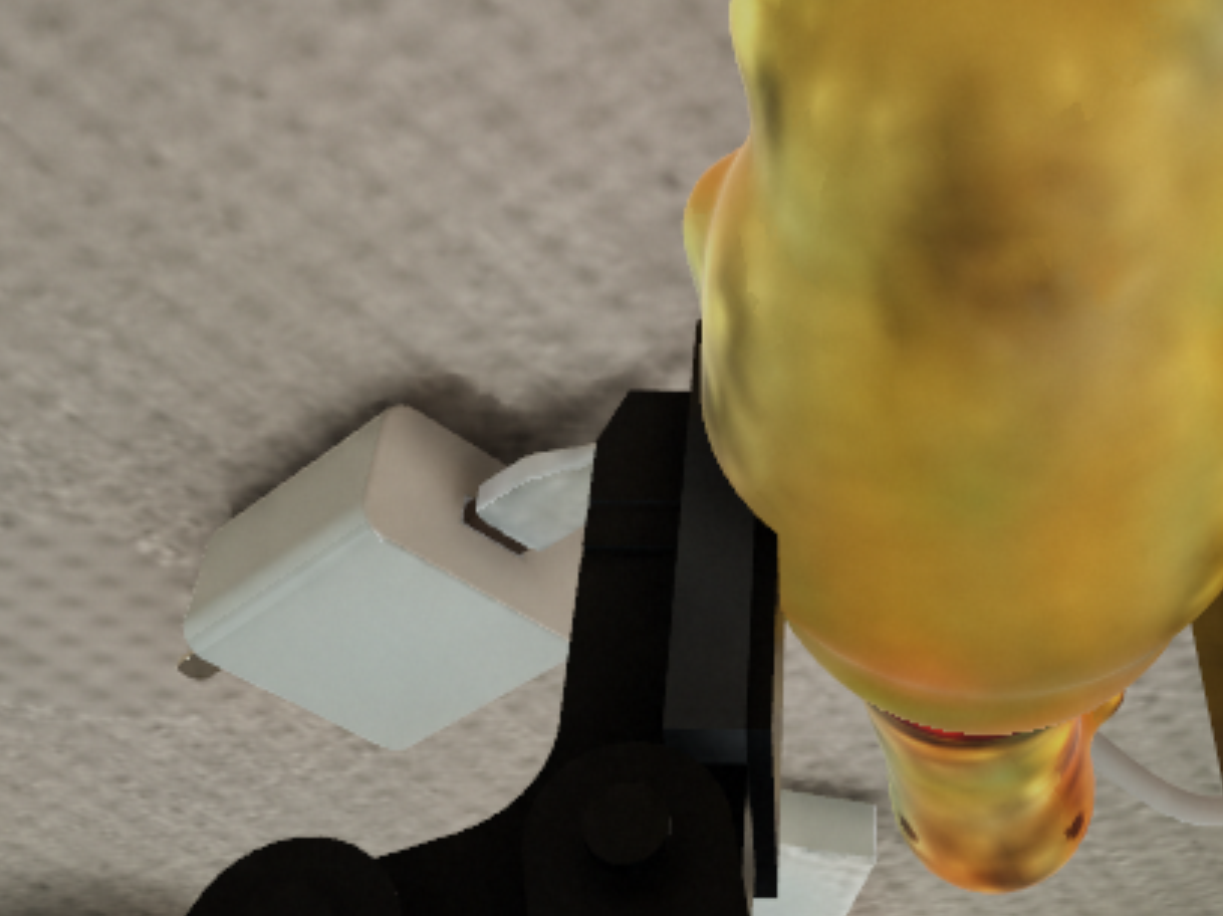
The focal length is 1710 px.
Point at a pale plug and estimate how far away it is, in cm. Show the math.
Position in the image: (561, 483)
Endpoints: (516, 461), (563, 536)
Span in pixels = √((563 − 516)² + (536 − 461)²) = 89 px
Actual span ≈ 1.5 cm
Depth = focal length × actual span ÷ span in pixels = 1710 × 1.5 ÷ 89 = 28.8 cm
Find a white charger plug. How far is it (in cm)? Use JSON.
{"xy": [329, 613], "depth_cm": 27.9}
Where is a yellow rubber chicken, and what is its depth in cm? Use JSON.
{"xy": [1107, 97], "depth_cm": 9.3}
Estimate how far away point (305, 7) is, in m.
0.23
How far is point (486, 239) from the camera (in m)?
0.26
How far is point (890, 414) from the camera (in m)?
0.10
